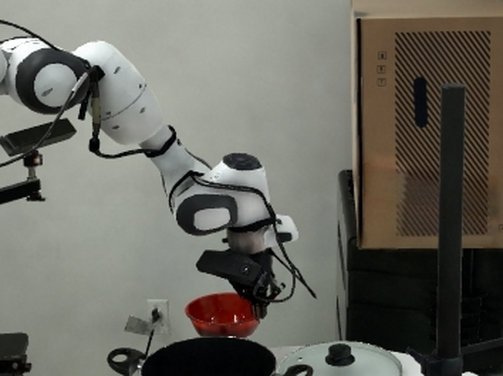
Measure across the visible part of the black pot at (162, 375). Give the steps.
True size: about 36.4 cm
Edges: (111, 367), (312, 367)
Apparent size = 312 - 111 = 201 px
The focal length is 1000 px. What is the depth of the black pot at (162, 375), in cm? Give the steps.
Depth = focal length * true size / apparent size = 1000 * 36.4 / 201 = 181.1 cm
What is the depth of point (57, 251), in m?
2.893
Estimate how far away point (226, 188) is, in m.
1.776
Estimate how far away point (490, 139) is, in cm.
201.9
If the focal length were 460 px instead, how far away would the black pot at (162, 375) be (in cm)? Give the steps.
Depth = focal length * true size / apparent size = 460 * 36.4 / 201 = 83.3 cm
